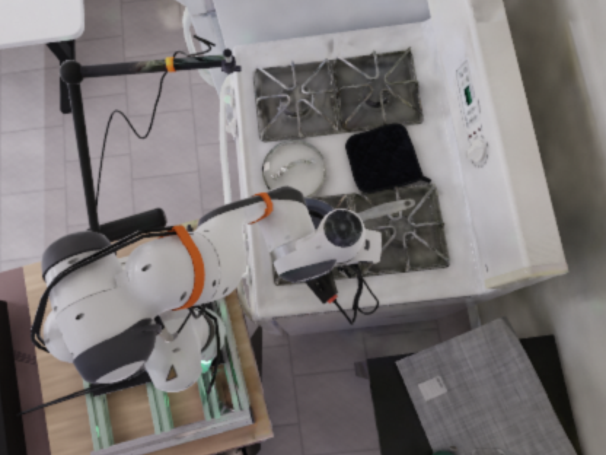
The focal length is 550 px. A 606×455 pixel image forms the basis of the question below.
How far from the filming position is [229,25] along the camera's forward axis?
148.5cm

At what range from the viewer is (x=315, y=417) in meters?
2.159

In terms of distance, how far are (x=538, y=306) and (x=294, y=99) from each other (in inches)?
35.70

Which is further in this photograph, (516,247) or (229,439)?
(229,439)

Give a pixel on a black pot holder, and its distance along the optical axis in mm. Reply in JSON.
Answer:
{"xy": [389, 149], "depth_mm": 1454}

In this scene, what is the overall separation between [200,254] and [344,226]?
296mm

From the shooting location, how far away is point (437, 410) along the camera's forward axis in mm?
1453

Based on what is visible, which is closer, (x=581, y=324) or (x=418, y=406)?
(x=581, y=324)

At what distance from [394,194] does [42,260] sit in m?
0.929

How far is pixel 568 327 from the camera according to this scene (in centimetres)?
142.8

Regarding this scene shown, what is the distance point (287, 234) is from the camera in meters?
0.990

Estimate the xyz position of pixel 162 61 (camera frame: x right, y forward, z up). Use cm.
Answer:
(-29.6, 114.0, 34.8)

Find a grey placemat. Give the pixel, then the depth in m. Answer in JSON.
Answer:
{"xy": [474, 401], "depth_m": 1.457}

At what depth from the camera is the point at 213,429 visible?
1.360 metres

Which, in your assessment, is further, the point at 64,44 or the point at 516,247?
the point at 64,44

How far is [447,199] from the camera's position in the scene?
4.675ft

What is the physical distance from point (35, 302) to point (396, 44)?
1.232 m

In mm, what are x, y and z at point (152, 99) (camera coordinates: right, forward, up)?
(-698, 2506, 590)

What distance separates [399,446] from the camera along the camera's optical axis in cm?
143.5
